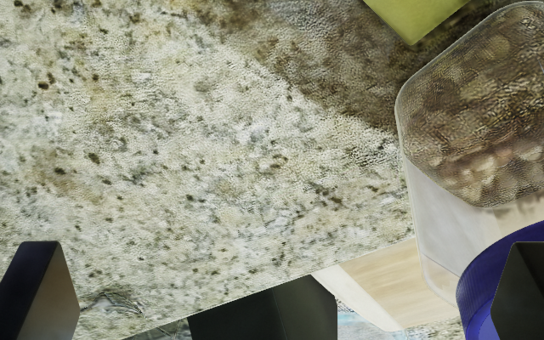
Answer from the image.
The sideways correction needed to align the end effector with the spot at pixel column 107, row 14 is 10.6 centimetres to the left.
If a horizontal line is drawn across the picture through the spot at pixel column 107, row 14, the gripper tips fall below it.
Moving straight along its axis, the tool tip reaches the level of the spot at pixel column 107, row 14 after 24.2 centimetres.
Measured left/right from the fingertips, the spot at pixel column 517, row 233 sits 10.3 centimetres to the right.
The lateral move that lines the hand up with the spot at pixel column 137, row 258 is 13.4 centimetres to the left.
